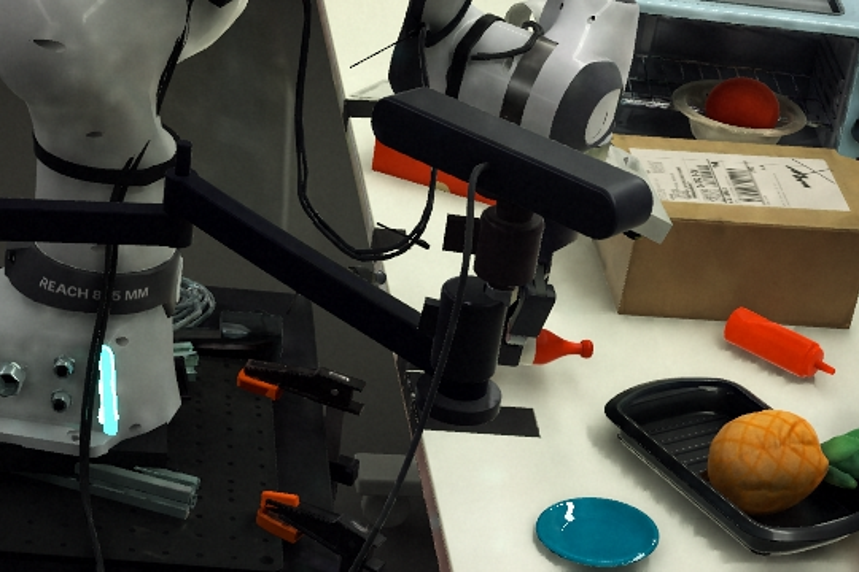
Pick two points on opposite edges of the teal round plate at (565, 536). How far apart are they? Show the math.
True size: about 9.9 cm
Opposite edges: (536, 532), (658, 532)
Size in the image = 658 - 536 = 122 px
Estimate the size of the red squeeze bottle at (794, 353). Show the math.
True size: about 11.3 cm
Opposite edges: (728, 320), (834, 373)
Size in the image = sqrt((834 - 728)^2 + (373 - 320)^2) = 119 px
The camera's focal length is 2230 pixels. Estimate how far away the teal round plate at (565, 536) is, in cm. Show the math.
Distance from the camera = focal length * true size / size in the image = 2230 * 9.9 / 122 = 181.0 cm
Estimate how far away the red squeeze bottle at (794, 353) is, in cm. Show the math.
Distance from the camera = focal length * true size / size in the image = 2230 * 11.3 / 119 = 211.8 cm
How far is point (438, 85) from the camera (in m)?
1.794
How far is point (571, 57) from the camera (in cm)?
177.8
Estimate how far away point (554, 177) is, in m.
1.185
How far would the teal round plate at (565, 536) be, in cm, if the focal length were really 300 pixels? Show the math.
Distance from the camera = focal length * true size / size in the image = 300 * 9.9 / 122 = 24.3 cm
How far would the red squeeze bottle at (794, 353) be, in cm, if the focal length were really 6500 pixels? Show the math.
Distance from the camera = focal length * true size / size in the image = 6500 * 11.3 / 119 = 617.2 cm
